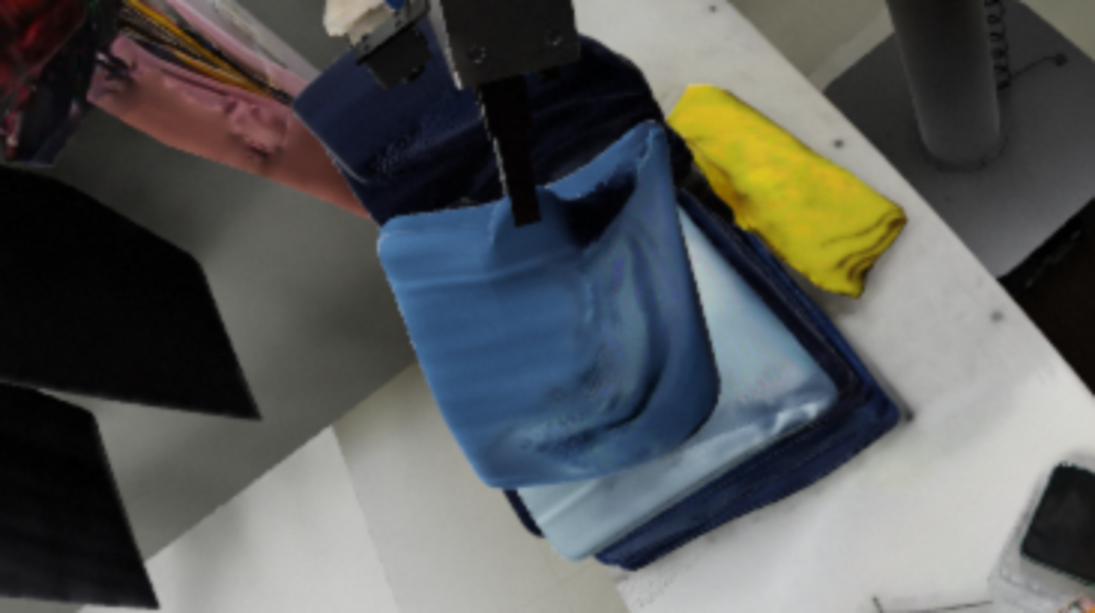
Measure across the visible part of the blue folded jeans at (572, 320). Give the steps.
True span: about 15.1 cm
Edge pixels: (424, 377), (693, 274)
Apparent span = sqrt((693 - 424)^2 + (377 - 274)^2) = 288 px
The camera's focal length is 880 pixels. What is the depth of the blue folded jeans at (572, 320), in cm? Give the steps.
Distance from the camera = focal length * true span / apparent span = 880 * 15.1 / 288 = 46.1 cm
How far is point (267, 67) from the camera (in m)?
1.473
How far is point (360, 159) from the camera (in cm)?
61.8
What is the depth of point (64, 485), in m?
1.813
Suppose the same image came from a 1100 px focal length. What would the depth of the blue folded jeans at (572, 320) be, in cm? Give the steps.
Distance from the camera = focal length * true span / apparent span = 1100 * 15.1 / 288 = 57.7 cm
